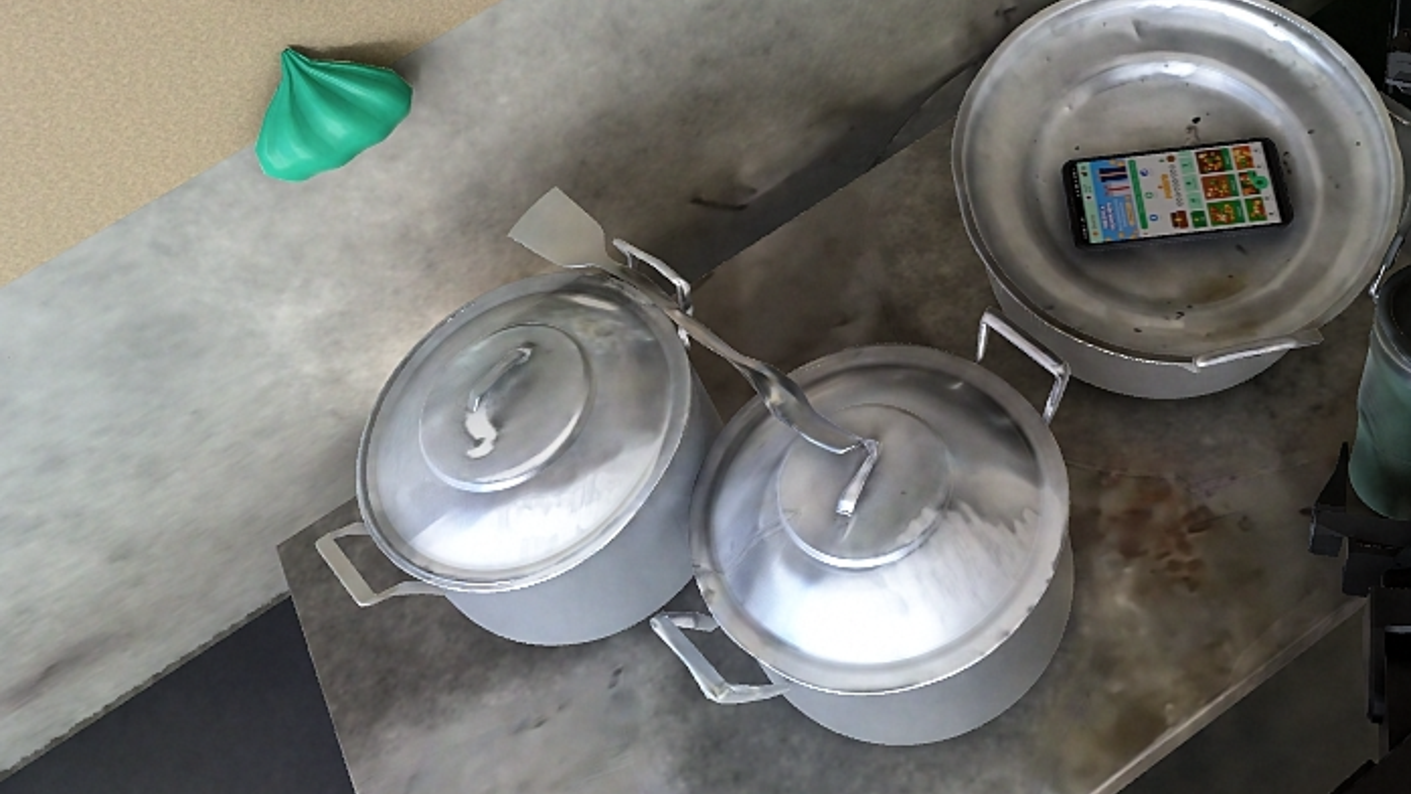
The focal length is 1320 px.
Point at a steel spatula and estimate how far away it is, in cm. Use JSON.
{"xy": [575, 248], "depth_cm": 109.0}
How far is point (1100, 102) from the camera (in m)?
1.095
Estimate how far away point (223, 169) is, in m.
1.066
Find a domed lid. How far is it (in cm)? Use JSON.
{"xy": [507, 481], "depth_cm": 93.4}
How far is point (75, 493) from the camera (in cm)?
118.5
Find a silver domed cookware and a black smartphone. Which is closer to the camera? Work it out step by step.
Silver domed cookware: pixel (818, 604), depth ≈ 87.3 cm
Black smartphone: pixel (1211, 173), depth ≈ 104.0 cm
Compare the depths: 87.3 < 104.0
Closer to the camera: silver domed cookware
